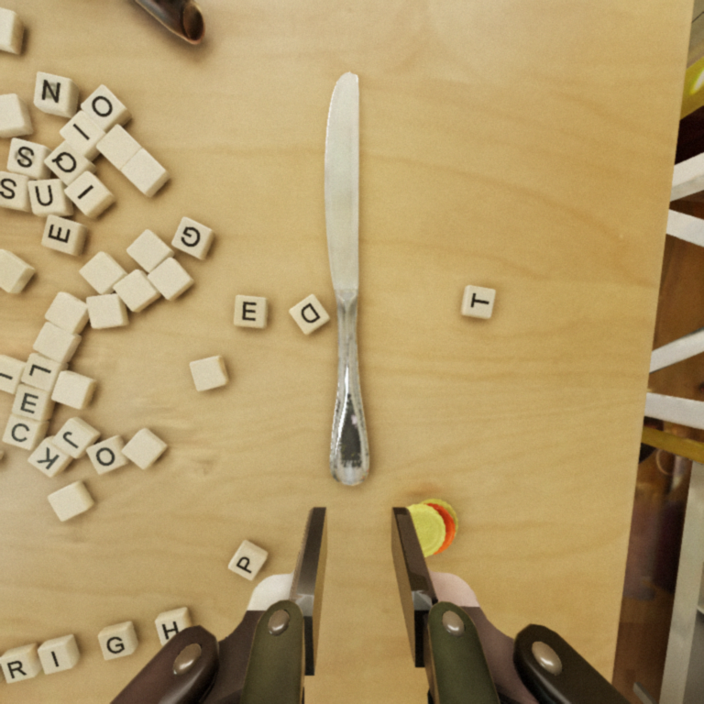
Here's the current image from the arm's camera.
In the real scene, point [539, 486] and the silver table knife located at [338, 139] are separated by 10.4 in, point to point.
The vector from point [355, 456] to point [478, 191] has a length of 7.4 in.
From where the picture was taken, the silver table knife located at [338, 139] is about 5.5 in away.
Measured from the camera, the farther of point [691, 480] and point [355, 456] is point [691, 480].
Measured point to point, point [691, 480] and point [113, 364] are 68.5 in apart.
